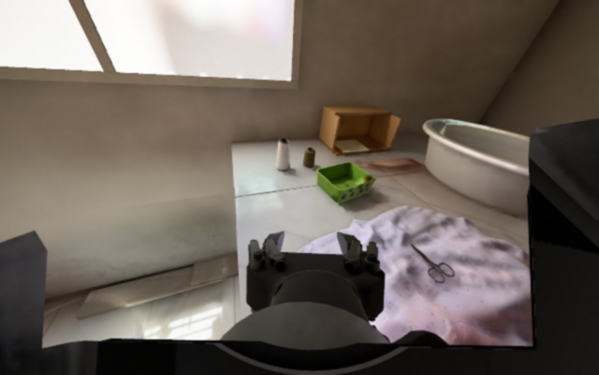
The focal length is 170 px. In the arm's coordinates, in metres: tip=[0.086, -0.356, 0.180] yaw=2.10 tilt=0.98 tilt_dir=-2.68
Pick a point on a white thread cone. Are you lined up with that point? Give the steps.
White thread cone: at (282, 154)
Going straight down, the gripper lands at: (301, 284)
Gap right in the picture ≈ -0.081 m
Gap up in the picture ≈ 0.388 m
Picture right, in the arm's axes = (cos(yaw), sin(yaw)) = (cos(2.10), sin(2.10)) = (-0.505, 0.863)
Picture up, in the arm's axes = (-sin(yaw), cos(yaw)) = (-0.863, -0.505)
Move = gap right · picture right + gap up · picture up = -0.081 · (-0.505, 0.863) + 0.388 · (-0.863, -0.505) = (-0.294, -0.266) m
Target = tip + move = (0.086, -0.356) + (-0.294, -0.266) = (-0.208, -0.622) m
Length of the move = √((-0.294)² + (-0.266)²) = 0.396 m
Lined up (within 0.02 m)? 0.396 ≥ 0.02, so no
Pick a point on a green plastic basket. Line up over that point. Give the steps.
Green plastic basket: at (359, 186)
Going straight down, the gripper lands at: (301, 284)
Gap right in the picture ≈ 0.159 m
Gap up in the picture ≈ 0.262 m
Picture right, in the arm's axes = (cos(yaw), sin(yaw)) = (cos(2.10), sin(2.10)) = (-0.505, 0.863)
Picture up, in the arm's axes = (-sin(yaw), cos(yaw)) = (-0.863, -0.505)
Move = gap right · picture right + gap up · picture up = 0.159 · (-0.505, 0.863) + 0.262 · (-0.863, -0.505) = (-0.306, 0.005) m
Target = tip + move = (0.086, -0.356) + (-0.306, 0.005) = (-0.220, -0.351) m
Length of the move = √((-0.306)² + 0.005²) = 0.306 m
Lined up already (within 0.02 m)? 0.306 ≥ 0.02, so no
